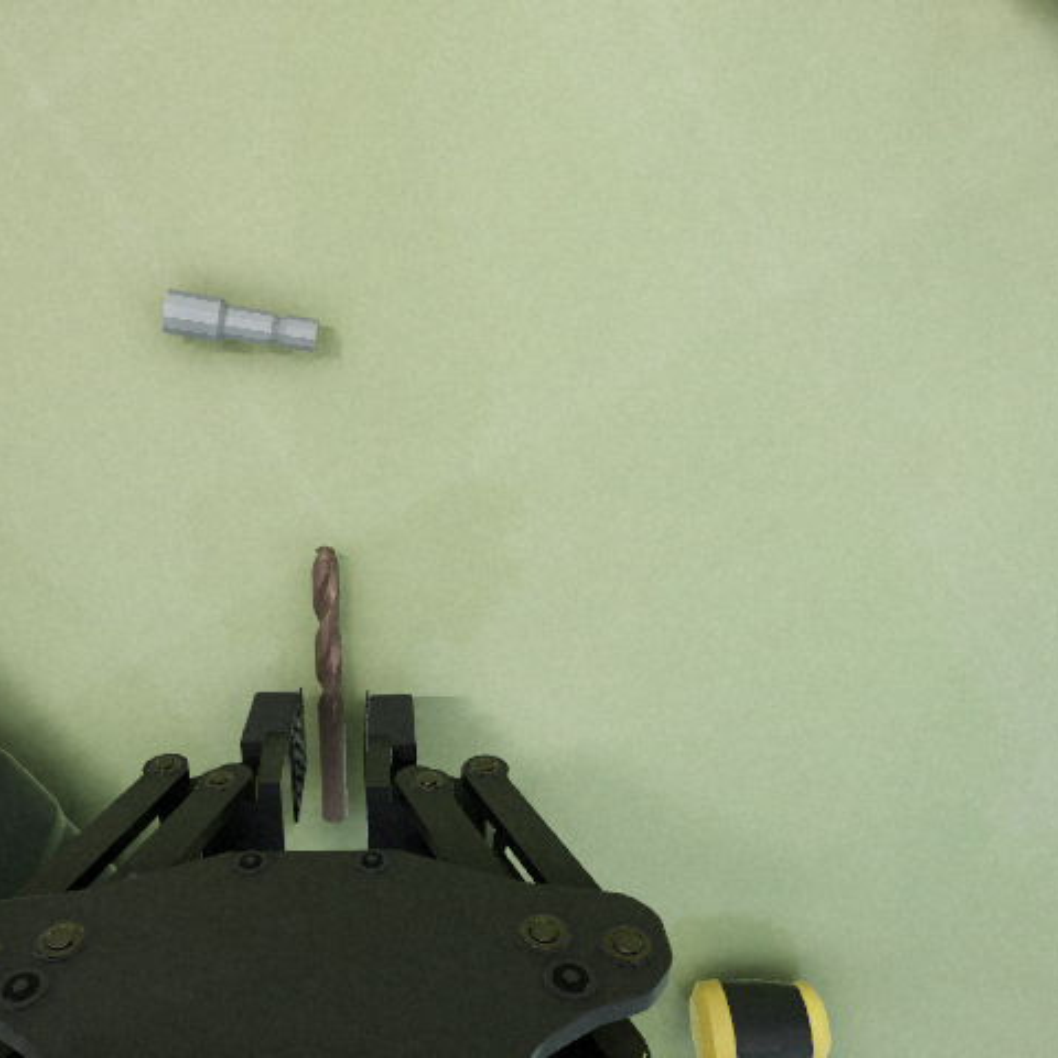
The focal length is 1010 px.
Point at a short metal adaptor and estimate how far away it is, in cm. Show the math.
Position in the image: (300, 331)
Endpoints: (163, 310), (317, 336)
Apparent size = √((317 - 163)² + (336 - 310)²) = 156 px
True size ≈ 2.5 cm
Depth = focal length · true size / apparent size = 1010 · 2.5 / 156 = 16.2 cm
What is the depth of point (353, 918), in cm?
12.8
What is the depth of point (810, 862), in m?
0.218
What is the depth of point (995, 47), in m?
0.158
